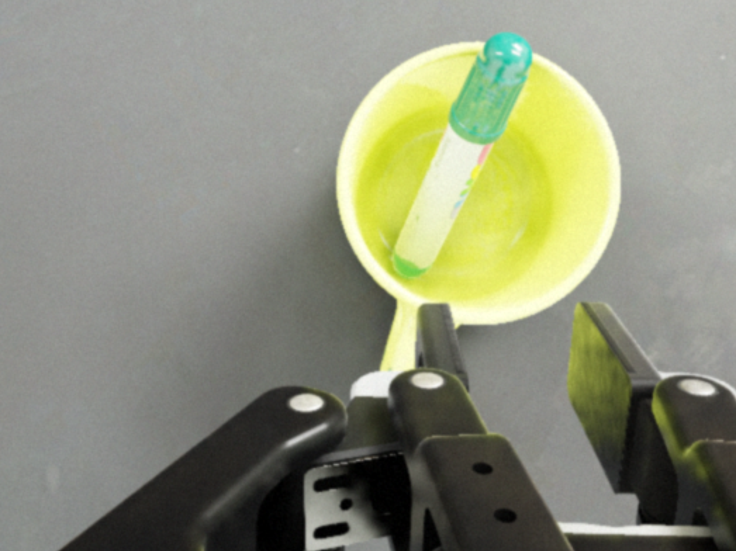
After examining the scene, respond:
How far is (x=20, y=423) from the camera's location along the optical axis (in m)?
0.346

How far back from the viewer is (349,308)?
0.346 metres

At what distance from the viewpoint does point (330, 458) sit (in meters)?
0.119

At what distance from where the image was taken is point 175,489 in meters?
0.101

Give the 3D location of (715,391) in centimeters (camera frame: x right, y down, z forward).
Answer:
(5.2, 1.7, 12.7)

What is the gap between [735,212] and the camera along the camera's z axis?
34.5cm

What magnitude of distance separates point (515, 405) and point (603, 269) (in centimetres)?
6.7

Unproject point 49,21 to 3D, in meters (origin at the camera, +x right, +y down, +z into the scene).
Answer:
(-0.136, -0.108, 0.345)

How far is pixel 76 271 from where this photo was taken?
34.6 cm

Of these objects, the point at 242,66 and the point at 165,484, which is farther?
the point at 242,66

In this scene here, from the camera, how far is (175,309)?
1.135 ft

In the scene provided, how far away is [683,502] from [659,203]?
0.839ft

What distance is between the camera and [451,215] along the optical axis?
29.2 centimetres

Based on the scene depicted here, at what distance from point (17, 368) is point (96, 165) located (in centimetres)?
9.2

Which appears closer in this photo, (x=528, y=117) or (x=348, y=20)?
(x=528, y=117)

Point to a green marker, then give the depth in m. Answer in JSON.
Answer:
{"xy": [415, 250], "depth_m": 0.310}

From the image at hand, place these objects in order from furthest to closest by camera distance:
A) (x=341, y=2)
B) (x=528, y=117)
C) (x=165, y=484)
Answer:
(x=341, y=2) > (x=528, y=117) > (x=165, y=484)

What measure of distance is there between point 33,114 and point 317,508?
28.2 centimetres
